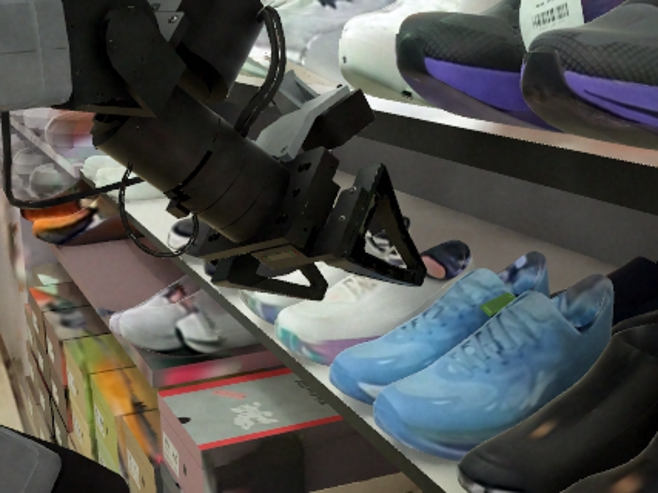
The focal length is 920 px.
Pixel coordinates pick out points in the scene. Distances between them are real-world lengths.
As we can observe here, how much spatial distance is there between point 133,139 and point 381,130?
33.2cm

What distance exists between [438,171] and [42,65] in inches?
57.58

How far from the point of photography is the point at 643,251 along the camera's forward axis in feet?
4.43

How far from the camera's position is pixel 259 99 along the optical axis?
1.749ft

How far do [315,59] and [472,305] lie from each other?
293mm

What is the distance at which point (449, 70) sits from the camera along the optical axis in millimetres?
577

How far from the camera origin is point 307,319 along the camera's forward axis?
1.02 m

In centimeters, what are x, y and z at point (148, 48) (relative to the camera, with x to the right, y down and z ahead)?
(-9.2, -10.1, 46.6)

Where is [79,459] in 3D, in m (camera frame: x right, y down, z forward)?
(-0.128, 0.110, 0.472)

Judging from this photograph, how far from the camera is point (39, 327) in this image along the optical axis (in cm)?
239.3

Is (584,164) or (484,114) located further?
(484,114)

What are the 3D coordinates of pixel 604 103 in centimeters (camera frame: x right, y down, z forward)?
(14.5, -7.5, 48.2)

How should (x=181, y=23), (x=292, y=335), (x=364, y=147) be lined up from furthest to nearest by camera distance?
(x=364, y=147), (x=292, y=335), (x=181, y=23)

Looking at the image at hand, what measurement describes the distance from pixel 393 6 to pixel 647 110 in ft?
1.11

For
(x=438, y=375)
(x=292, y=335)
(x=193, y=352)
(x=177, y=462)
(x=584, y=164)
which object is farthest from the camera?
(x=193, y=352)

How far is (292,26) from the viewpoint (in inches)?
35.71

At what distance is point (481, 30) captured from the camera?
57.5 centimetres

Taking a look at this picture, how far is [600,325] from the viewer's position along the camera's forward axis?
871 mm

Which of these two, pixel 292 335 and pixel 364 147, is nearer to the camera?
pixel 292 335

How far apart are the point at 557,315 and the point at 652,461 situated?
0.23 meters

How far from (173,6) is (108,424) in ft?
4.58

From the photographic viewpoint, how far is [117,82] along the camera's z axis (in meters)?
0.46
